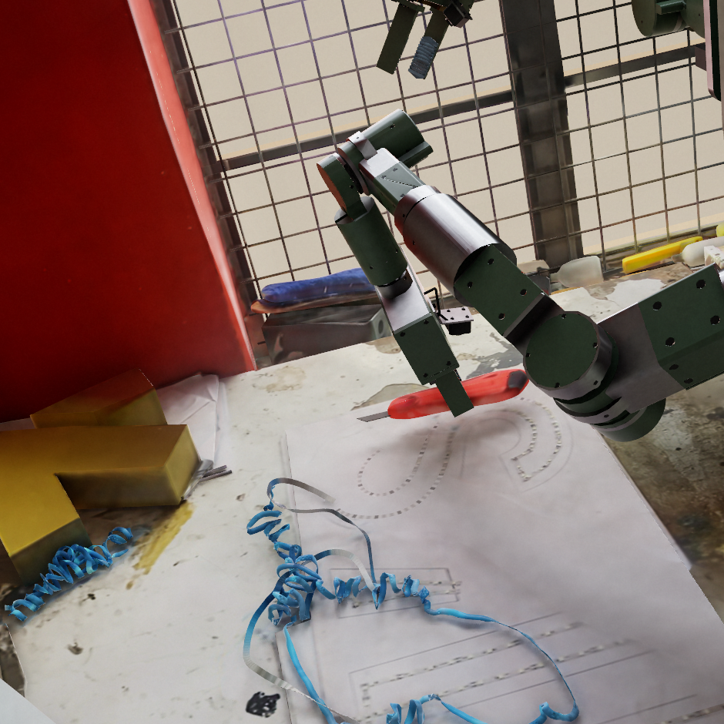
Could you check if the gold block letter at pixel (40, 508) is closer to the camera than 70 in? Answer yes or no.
Yes
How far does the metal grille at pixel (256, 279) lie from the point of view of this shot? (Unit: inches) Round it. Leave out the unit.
58
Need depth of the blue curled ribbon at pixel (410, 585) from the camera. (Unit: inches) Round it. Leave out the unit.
36
